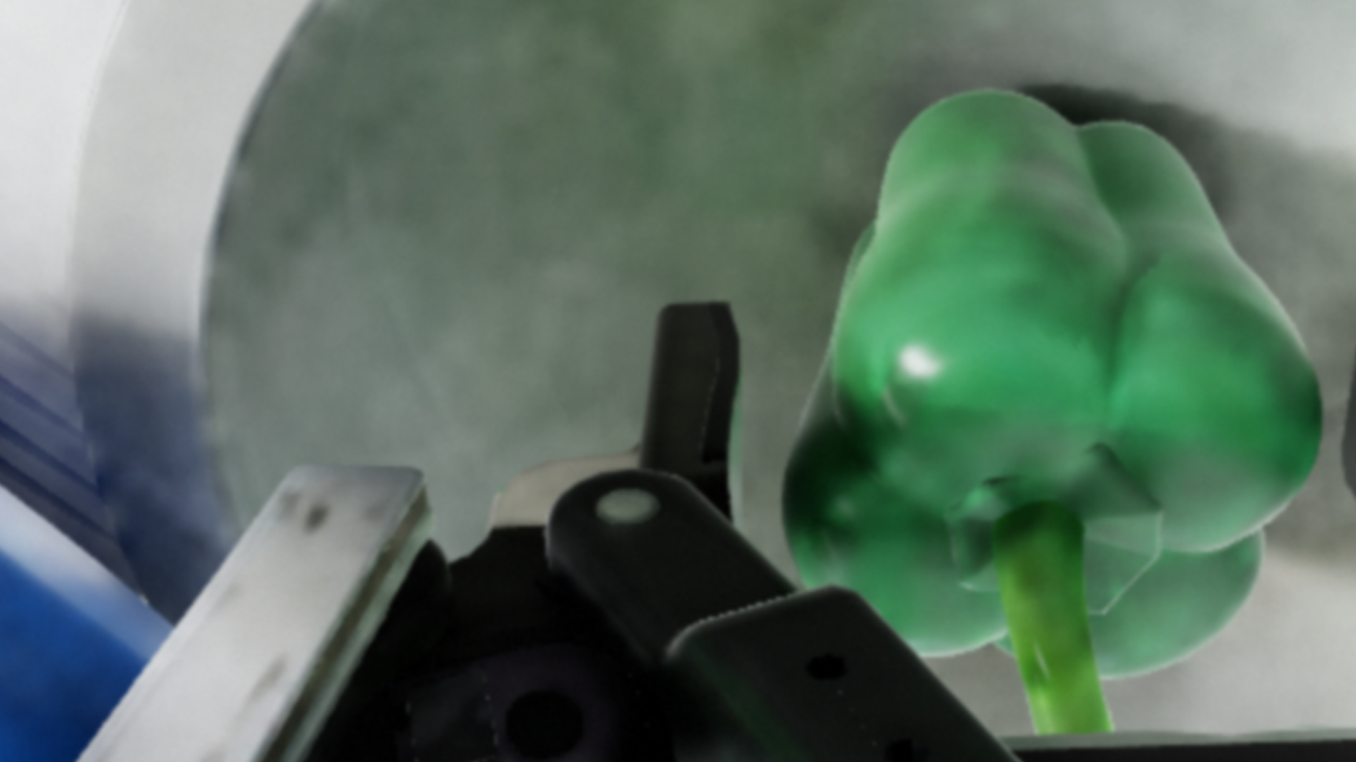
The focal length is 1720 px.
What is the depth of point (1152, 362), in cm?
14.2
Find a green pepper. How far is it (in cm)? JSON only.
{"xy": [1007, 410], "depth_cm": 14.2}
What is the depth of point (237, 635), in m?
0.10
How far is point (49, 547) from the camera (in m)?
0.14
